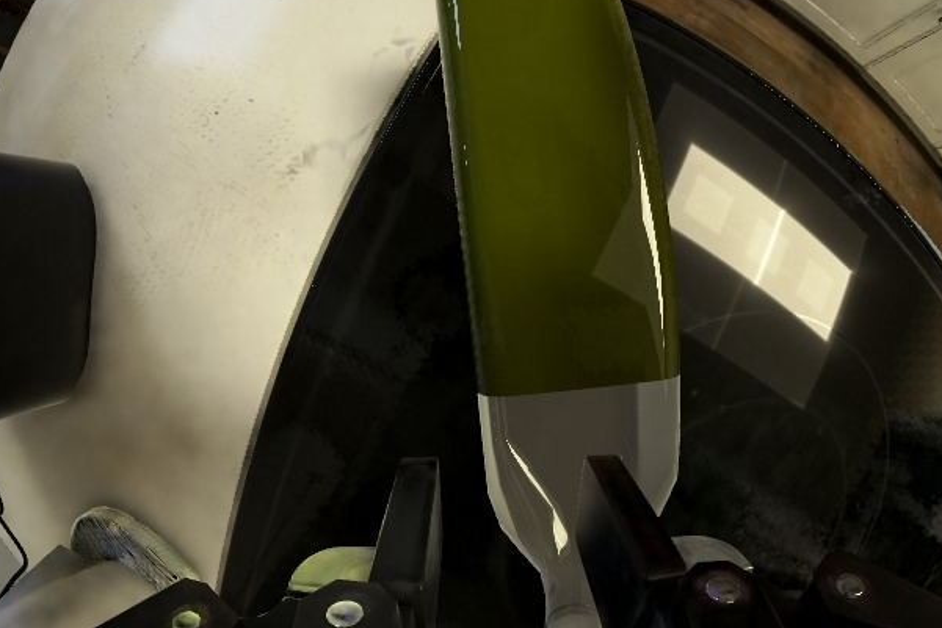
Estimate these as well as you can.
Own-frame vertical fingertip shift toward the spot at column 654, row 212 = up
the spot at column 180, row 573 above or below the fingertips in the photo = below
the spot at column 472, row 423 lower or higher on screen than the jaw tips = higher
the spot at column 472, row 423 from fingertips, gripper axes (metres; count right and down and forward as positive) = [-0.007, +0.018, +0.080]
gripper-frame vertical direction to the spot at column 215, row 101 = up
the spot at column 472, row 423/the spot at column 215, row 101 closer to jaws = spot at column 472, row 423
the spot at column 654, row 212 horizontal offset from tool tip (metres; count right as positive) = +0.038
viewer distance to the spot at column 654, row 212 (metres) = 0.095
